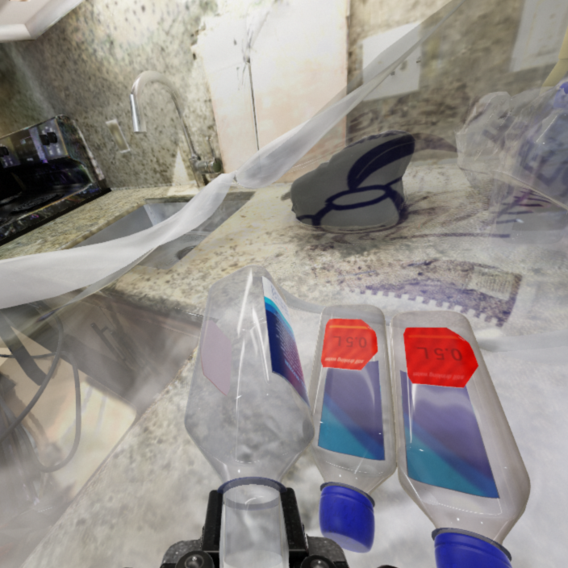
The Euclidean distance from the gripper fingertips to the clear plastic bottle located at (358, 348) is 14.5 cm.
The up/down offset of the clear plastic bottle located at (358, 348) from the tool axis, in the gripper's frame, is 6.3 cm up.
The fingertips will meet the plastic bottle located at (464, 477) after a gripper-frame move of 11.2 cm to the right, 0.6 cm up and 1.9 cm forward.
